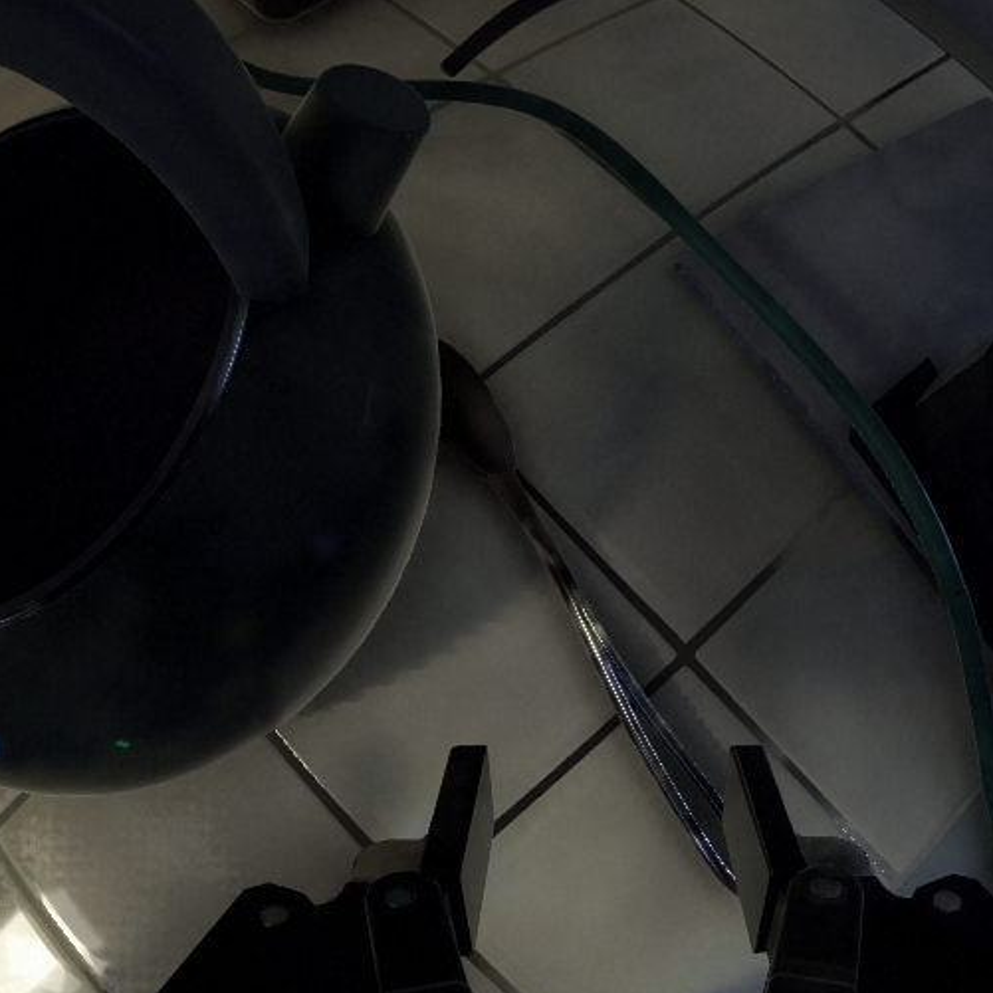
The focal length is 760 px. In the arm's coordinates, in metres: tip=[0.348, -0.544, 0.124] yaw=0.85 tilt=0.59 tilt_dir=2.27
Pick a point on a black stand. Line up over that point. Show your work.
Black stand: at (986, 399)
Spot straight below the gripper: (575, 754)
Error right in the picture: about 0.110 m
Error up in the picture: about 0.094 m
Picture right, in the arm's axes = (cos(yaw), sin(yaw)) = (cos(0.85), sin(0.85)) = (0.660, 0.751)
Picture up, in the arm's axes = (-sin(yaw), cos(yaw)) = (-0.751, 0.660)
Move = error right * picture right + error up * picture up = 0.110 * (0.660, 0.751) + 0.094 * (-0.751, 0.660) = (0.002, 0.145) m
Target = tip + move = (0.348, -0.544) + (0.002, 0.145) = (0.350, -0.399) m
Length of the move = sqrt(0.002^2 + 0.145^2) = 0.145 m
Lined up to begin with (within 0.02 m)? 0.145 >= 0.02, so no
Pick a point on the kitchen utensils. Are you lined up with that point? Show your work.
Kitchen utensils: at (470, 444)
Spot straight below the gripper: (575, 754)
Error right in the picture: about -0.033 m
Error up in the picture: about 0.094 m
Picture right, in the arm's axes = (cos(yaw), sin(yaw)) = (cos(0.85), sin(0.85)) = (0.660, 0.751)
Picture up, in the arm's axes = (-sin(yaw), cos(yaw)) = (-0.751, 0.660)
Move = error right * picture right + error up * picture up = -0.033 * (0.660, 0.751) + 0.094 * (-0.751, 0.660) = (-0.092, 0.037) m
Target = tip + move = (0.348, -0.544) + (-0.092, 0.037) = (0.256, -0.507) m
Length of the move = sqrt((-0.092)^2 + 0.037^2) = 0.099 m
Lined up (within 0.02 m)? 0.099 >= 0.02, so no
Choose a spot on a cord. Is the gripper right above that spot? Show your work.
Cord: at (682, 224)
Spot straight below the gripper: (575, 754)
Error right in the picture: about 0.030 m
Error up in the picture: about 0.157 m
Picture right, in the arm's axes = (cos(yaw), sin(yaw)) = (cos(0.85), sin(0.85)) = (0.660, 0.751)
Picture up, in the arm's axes = (-sin(yaw), cos(yaw)) = (-0.751, 0.660)
Move = error right * picture right + error up * picture up = 0.030 * (0.660, 0.751) + 0.157 * (-0.751, 0.660) = (-0.098, 0.126) m
Target = tip + move = (0.348, -0.544) + (-0.098, 0.126) = (0.250, -0.418) m
Length of the move = sqrt((-0.098)^2 + 0.126^2) = 0.160 m
Lined up (within 0.02 m)? 0.160 >= 0.02, so no
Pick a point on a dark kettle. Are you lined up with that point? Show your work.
Dark kettle: at (205, 316)
Spot straight below the gripper: (575, 754)
Error right in the picture: about -0.130 m
Error up in the picture: about 0.142 m
Picture right, in the arm's axes = (cos(yaw), sin(yaw)) = (cos(0.85), sin(0.85)) = (0.660, 0.751)
Picture up, in the arm's axes = (-sin(yaw), cos(yaw)) = (-0.751, 0.660)
Move = error right * picture right + error up * picture up = -0.130 * (0.660, 0.751) + 0.142 * (-0.751, 0.660) = (-0.192, -0.004) m
Target = tip + move = (0.348, -0.544) + (-0.192, -0.004) = (0.156, -0.548) m
Length of the move = sqrt((-0.192)^2 + (-0.004)^2) = 0.192 m
Lined up (within 0.02 m)? 0.192 >= 0.02, so no
